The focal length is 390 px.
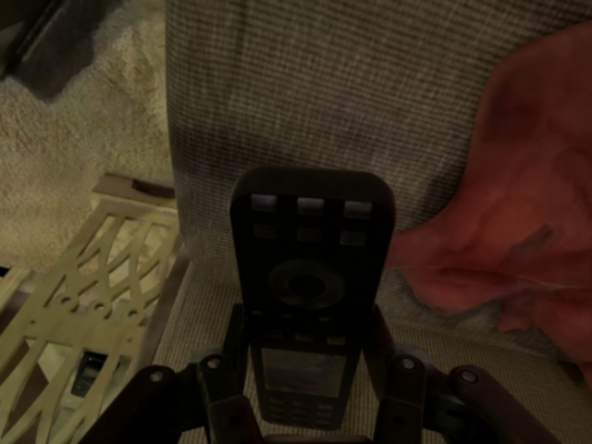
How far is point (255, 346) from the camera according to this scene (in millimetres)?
182

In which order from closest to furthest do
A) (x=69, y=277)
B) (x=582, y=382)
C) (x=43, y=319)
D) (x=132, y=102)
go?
(x=582, y=382)
(x=43, y=319)
(x=69, y=277)
(x=132, y=102)

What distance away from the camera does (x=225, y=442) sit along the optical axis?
9.7cm

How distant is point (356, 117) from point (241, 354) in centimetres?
22.4

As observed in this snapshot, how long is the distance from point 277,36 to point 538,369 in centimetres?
50.8

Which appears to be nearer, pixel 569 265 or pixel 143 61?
pixel 569 265

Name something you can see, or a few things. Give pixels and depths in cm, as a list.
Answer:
- long black remote control (327, 285): 14.1 cm

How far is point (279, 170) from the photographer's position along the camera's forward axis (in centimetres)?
12.2

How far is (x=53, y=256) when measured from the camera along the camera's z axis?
1148mm

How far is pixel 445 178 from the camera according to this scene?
344mm

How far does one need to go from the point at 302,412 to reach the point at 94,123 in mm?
805

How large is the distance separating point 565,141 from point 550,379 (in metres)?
0.353

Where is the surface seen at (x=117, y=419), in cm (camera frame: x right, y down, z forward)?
(-5.1, 5.7, 10.9)

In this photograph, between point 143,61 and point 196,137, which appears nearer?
point 196,137

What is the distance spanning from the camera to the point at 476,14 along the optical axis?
25.6 centimetres

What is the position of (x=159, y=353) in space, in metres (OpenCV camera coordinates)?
(-0.159, 0.154, 0.447)

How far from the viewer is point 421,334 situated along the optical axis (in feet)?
1.641

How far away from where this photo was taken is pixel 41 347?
599mm
